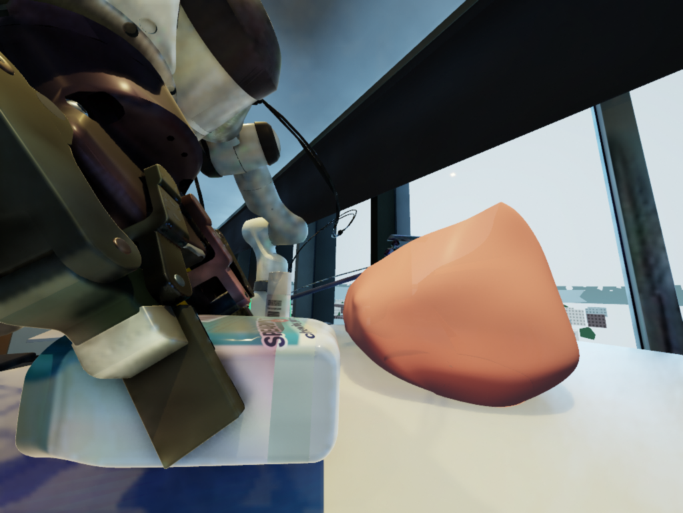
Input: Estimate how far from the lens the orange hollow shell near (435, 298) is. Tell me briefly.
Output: 6.9 inches from the camera.
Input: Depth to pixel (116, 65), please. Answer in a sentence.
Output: It's roughly 3.6 inches from the lens.
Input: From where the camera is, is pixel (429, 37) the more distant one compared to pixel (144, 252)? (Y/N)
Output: Y
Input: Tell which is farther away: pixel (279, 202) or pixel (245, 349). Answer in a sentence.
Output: It would be pixel (279, 202).
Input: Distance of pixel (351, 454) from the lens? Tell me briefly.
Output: Looks like 4.3 inches.
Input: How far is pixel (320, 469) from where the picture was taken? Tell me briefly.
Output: Estimated at 3.9 inches.
